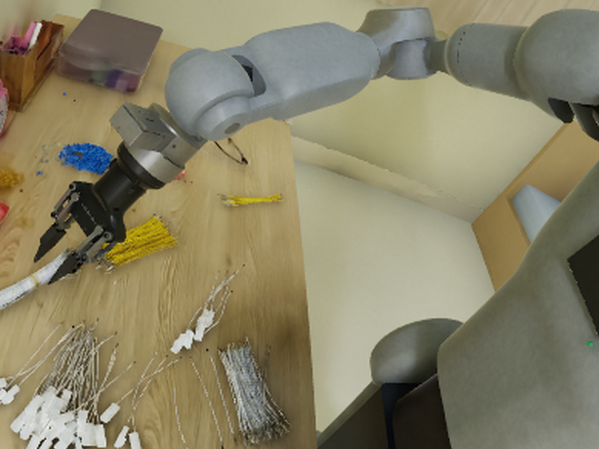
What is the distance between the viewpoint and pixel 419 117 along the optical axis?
221.7 cm

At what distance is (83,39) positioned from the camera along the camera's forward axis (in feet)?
2.889

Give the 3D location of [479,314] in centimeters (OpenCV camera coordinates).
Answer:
(16.7, 7.9, 42.2)

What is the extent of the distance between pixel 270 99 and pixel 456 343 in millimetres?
317

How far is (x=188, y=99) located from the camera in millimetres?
469

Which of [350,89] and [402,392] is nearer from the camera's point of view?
[402,392]

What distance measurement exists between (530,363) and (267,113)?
14.56 inches

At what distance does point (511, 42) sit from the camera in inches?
19.04

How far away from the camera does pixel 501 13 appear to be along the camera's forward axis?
5.780 feet

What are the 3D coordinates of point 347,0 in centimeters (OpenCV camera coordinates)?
(20.8, -88.3, 178.2)

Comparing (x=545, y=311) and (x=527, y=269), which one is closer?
(x=545, y=311)

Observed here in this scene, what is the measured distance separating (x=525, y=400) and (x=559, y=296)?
8.4cm

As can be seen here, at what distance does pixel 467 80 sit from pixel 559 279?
0.334m

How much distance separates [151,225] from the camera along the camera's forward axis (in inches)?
27.72

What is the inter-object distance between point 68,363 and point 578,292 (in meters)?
0.526

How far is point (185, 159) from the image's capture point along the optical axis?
20.16 inches

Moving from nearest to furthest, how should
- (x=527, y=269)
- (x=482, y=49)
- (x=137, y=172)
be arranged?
(x=527, y=269), (x=137, y=172), (x=482, y=49)

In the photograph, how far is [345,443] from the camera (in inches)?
23.67

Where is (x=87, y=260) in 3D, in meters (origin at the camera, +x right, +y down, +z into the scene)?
(-0.243, 0.040, 0.517)

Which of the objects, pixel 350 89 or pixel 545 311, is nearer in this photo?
pixel 545 311

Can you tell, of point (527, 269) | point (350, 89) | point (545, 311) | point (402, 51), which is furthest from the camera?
point (402, 51)

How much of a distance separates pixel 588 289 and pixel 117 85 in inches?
34.63

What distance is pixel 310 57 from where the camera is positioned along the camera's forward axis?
0.548m
